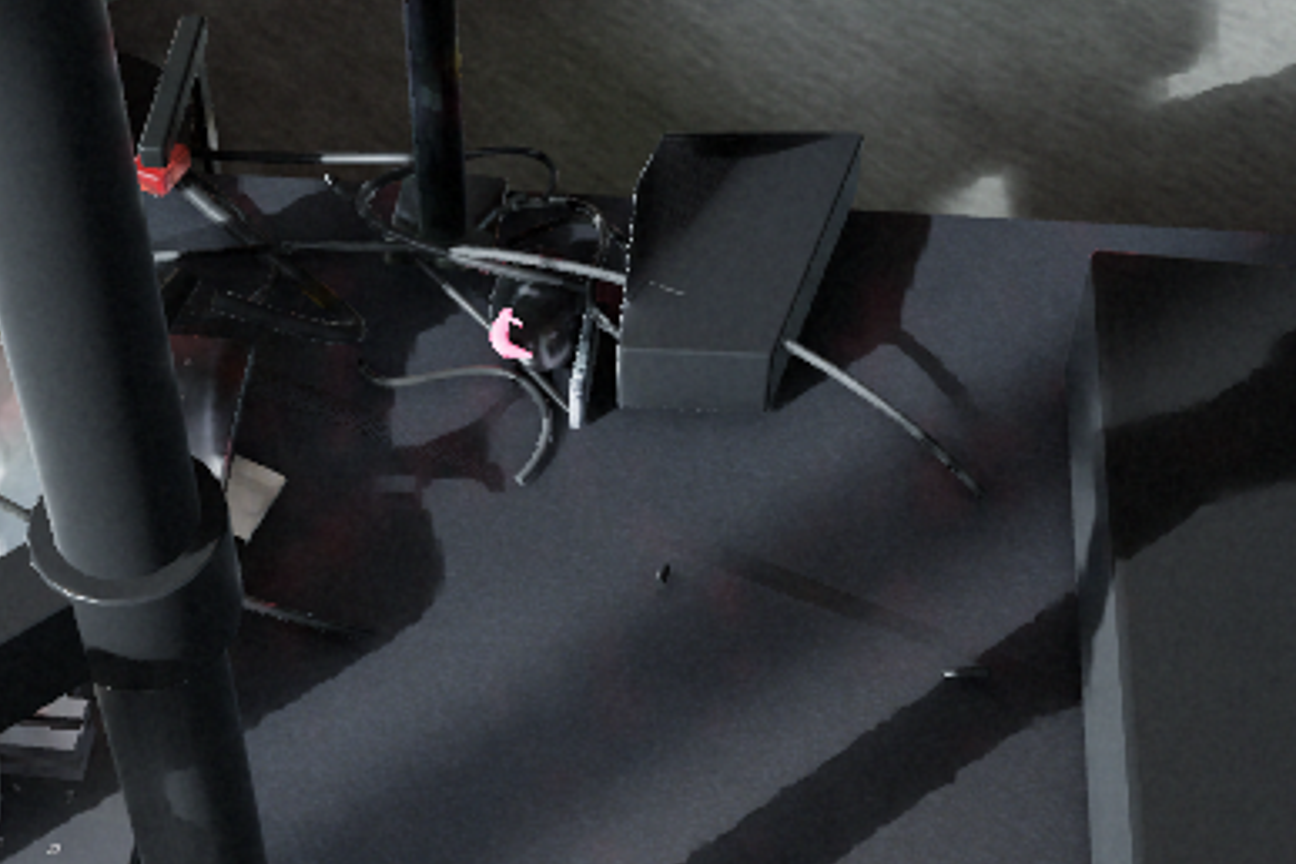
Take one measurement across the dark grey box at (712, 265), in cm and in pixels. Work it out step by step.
Physical size: about 10.1 cm
Opposite edges: (629, 256), (820, 277)
Size in pixels = sqrt((820 - 629)^2 + (277 - 256)^2) = 192 px
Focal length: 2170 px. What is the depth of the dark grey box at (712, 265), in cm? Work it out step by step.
Depth = focal length * physical size / size in pixels = 2170 * 10.1 / 192 = 114.2 cm
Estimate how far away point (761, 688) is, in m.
0.991
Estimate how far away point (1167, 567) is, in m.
0.919
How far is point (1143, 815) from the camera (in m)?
0.837
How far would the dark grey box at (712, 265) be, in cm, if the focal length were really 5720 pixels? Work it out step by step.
Depth = focal length * physical size / size in pixels = 5720 * 10.1 / 192 = 300.9 cm
